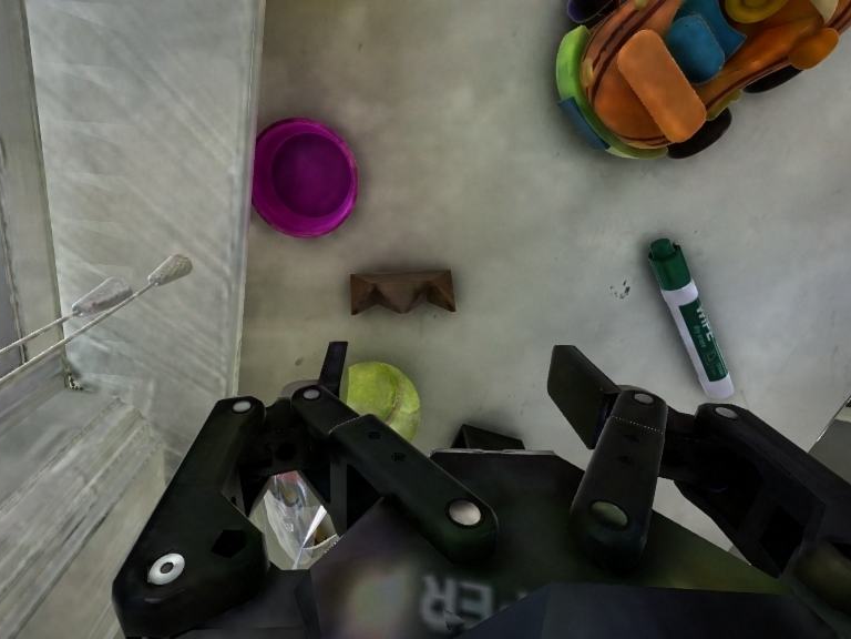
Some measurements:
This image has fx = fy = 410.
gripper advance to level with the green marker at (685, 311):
8.0 cm
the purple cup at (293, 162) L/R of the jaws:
left
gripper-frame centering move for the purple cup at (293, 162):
7.7 cm left, 7.5 cm up
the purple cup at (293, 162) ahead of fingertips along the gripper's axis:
9.5 cm
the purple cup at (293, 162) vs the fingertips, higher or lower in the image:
higher
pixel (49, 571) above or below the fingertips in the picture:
below
